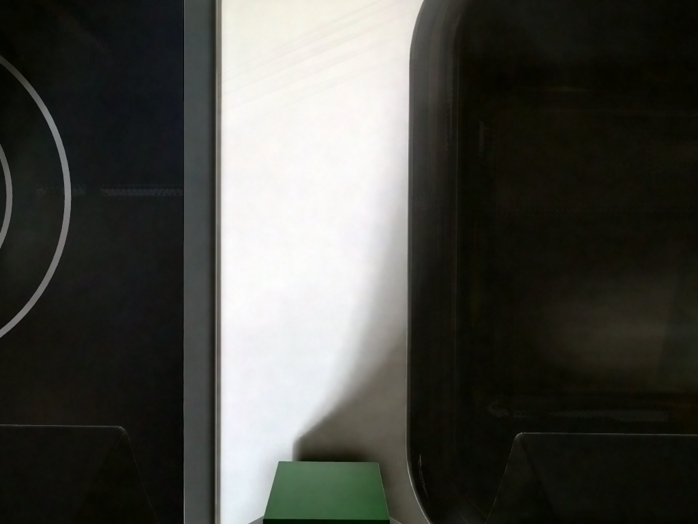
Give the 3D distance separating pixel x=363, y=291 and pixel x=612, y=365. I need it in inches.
4.6 inches

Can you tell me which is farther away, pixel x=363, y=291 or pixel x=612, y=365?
pixel x=612, y=365

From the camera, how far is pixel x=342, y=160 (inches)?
6.8 inches

